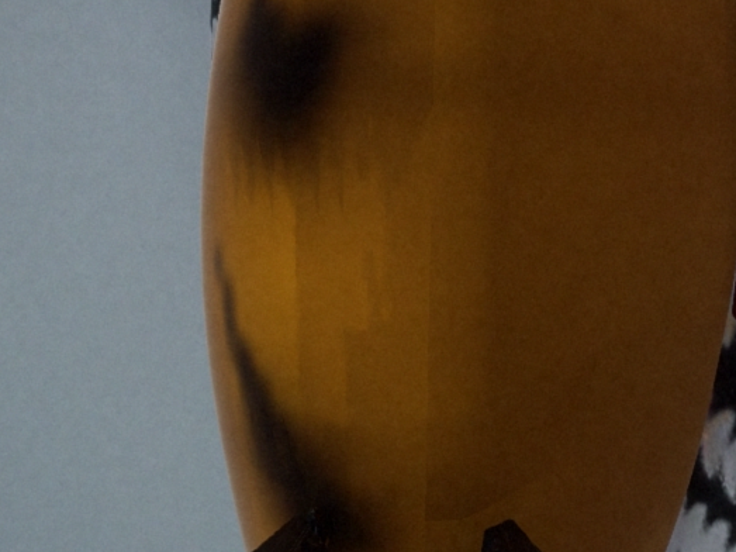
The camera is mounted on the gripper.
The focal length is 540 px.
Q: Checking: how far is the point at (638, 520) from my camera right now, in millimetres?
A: Roughly 113 millimetres
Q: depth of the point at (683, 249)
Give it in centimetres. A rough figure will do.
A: Roughly 10 centimetres
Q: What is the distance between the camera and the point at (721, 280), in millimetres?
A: Roughly 118 millimetres
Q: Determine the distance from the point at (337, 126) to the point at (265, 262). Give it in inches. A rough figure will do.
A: Roughly 1 inch
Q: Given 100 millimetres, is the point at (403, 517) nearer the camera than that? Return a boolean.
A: True
